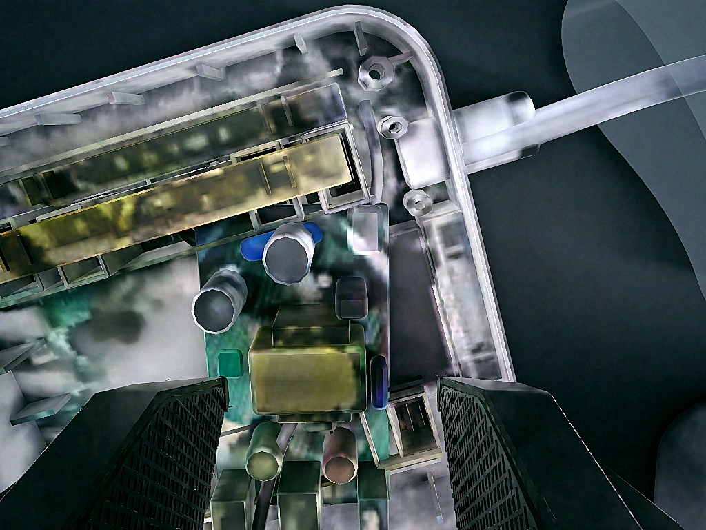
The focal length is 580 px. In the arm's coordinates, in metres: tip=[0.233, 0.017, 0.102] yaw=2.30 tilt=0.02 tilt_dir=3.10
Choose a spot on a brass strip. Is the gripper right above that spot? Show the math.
Brass strip: at (147, 221)
Where the gripper would land: (324, 378)
Gap right in the image ~ -0.030 m
Gap up in the image ~ 0.025 m
Image right, in the arm's axes = (cos(yaw), sin(yaw)) = (cos(2.30), sin(2.30)) = (-0.666, 0.746)
Image up, in the arm's axes = (-sin(yaw), cos(yaw)) = (-0.746, -0.666)
Move = gap right * image right + gap up * image up = -0.030 * (-0.666, 0.746) + 0.025 * (-0.746, -0.666) = (0.001, -0.039) m
Target = tip + move = (0.233, 0.017) + (0.001, -0.039) = (0.234, -0.022) m
Distance to move = sqrt(0.001**2 + (-0.039)**2) = 0.039 m
Lined up (within 0.02 m)? 0.039 >= 0.02, so no
